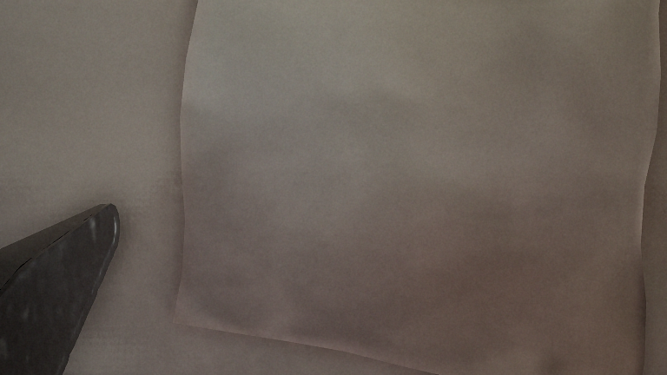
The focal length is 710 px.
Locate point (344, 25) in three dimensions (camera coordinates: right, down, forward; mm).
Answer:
(2, -31, 134)

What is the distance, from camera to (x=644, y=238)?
0.449ft

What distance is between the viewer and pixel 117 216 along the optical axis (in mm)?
125

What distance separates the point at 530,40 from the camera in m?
0.13

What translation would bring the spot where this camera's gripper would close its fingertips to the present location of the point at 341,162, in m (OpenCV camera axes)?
(-0.011, -0.005, 0.001)

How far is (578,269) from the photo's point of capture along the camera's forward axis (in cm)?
13.6

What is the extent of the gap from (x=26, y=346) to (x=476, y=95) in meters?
0.09

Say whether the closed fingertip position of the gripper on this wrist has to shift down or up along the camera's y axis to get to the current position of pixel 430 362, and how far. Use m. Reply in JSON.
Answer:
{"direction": "down", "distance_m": 0.034}

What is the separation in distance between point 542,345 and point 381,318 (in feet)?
0.10

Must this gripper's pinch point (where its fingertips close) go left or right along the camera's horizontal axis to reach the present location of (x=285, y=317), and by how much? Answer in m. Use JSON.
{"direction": "left", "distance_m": 0.022}

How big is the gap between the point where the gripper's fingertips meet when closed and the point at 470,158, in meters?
0.01

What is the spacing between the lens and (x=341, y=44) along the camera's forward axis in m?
0.14

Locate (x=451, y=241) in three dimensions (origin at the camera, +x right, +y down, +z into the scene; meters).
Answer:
(0.023, 0.010, 0.136)

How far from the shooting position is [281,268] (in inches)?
5.42

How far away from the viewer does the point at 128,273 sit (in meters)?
0.14

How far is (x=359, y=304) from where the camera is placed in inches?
5.41

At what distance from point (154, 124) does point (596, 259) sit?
0.09 m

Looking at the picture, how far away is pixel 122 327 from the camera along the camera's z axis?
142mm

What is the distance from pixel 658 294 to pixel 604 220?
0.061 ft

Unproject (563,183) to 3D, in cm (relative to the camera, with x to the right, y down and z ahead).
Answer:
(4.4, -0.1, 13.5)

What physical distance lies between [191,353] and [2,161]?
0.176ft
